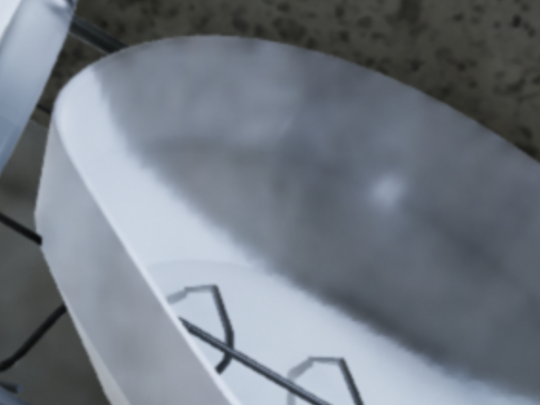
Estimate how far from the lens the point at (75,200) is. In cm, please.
70.7 centimeters.
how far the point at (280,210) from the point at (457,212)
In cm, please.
5.4 centimeters.
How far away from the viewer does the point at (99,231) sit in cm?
69.4 centimeters.
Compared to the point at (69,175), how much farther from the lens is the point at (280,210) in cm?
14.3 centimeters.
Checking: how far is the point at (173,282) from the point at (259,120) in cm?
6.4 centimeters.
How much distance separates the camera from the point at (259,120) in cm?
85.2 centimeters.
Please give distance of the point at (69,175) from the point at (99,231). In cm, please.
2.2 centimeters.
